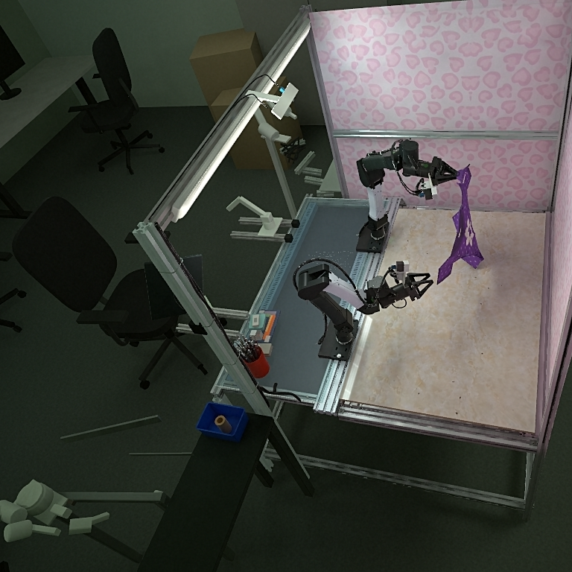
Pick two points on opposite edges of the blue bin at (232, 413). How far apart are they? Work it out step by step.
Physical size: about 17.6 cm
Edges: (200, 416), (245, 426)
Size in the image = sqrt((245 - 200)^2 + (426 - 416)^2) = 46 px
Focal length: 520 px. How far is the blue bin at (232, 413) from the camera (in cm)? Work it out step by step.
Depth = focal length * physical size / size in the image = 520 * 17.6 / 46 = 199.0 cm
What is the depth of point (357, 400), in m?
1.962
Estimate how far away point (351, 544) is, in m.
2.345
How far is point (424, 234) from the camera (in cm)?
249.1
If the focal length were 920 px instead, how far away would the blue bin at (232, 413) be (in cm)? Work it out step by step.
Depth = focal length * physical size / size in the image = 920 * 17.6 / 46 = 352.0 cm
